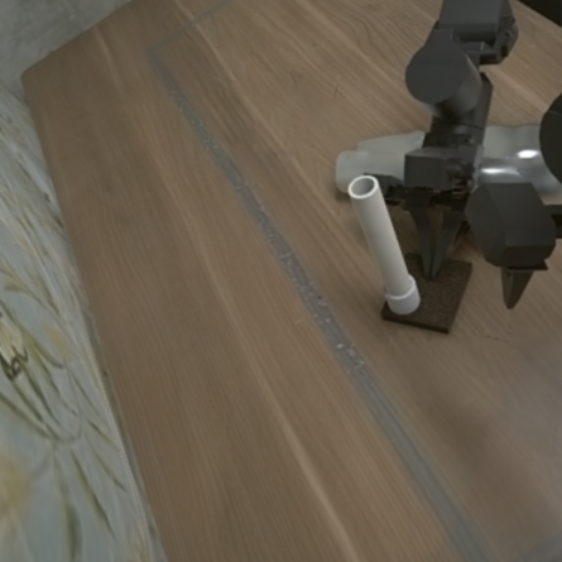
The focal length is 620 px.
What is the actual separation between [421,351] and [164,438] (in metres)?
0.301

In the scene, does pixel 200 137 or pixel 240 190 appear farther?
pixel 200 137

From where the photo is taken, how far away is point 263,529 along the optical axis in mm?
599

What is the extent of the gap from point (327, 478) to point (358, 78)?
1.892 ft

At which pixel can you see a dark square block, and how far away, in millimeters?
[443,297], 653 millimeters

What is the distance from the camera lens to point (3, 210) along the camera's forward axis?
63.1cm

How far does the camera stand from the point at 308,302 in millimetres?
727

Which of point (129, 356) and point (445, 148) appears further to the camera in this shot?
point (129, 356)

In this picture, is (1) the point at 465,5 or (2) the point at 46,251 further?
(2) the point at 46,251

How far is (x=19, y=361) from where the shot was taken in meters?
0.394

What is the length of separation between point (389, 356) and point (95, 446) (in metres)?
0.329

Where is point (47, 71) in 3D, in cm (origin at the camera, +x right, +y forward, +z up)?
(-46.8, 126.1, 41.8)

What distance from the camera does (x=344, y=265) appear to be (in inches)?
29.04

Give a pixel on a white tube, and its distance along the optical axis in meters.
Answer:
(373, 210), 0.538 meters

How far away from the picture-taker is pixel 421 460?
58.2 cm

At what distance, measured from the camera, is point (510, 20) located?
2.055ft

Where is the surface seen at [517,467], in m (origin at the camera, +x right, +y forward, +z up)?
(0.211, 0.548, -0.167)

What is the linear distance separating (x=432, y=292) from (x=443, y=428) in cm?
14.8

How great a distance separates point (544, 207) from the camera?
1.330 ft
